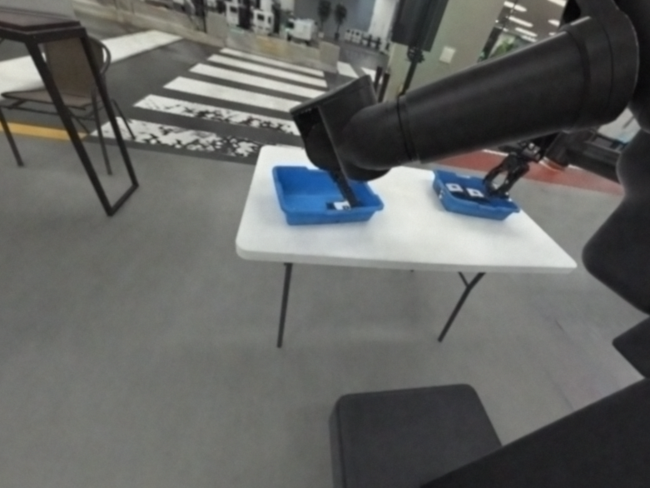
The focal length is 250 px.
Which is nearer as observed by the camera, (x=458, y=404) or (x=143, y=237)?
(x=458, y=404)

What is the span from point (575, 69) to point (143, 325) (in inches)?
60.79

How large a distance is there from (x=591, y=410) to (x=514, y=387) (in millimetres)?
1241

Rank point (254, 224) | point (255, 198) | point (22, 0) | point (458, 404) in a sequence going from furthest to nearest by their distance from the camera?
point (22, 0)
point (458, 404)
point (255, 198)
point (254, 224)

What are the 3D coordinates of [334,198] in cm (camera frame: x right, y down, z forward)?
(4.8, -17.4, 86.3)

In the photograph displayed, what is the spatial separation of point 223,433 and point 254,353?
28.1 centimetres

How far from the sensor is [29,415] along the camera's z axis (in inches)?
40.02

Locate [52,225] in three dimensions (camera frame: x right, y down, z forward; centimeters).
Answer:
(-146.4, -13.6, 153.4)

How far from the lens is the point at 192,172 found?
2069 millimetres

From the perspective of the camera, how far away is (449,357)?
1353 millimetres

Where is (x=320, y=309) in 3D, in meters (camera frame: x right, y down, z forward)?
(0.002, 0.334, 1.432)

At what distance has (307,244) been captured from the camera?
0.698 metres

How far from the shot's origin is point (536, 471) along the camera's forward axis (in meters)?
0.427

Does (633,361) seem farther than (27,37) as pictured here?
No

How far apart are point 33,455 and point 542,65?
1535 mm

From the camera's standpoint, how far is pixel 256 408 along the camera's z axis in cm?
110.4

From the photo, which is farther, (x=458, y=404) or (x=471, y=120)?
(x=458, y=404)

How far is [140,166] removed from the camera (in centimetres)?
200.6

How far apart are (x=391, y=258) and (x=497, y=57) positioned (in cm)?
55.9

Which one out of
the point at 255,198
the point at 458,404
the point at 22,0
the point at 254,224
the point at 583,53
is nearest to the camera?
the point at 583,53

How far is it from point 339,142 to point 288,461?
3.764 feet

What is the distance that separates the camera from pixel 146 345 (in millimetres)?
1202

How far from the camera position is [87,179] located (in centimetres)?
182.1
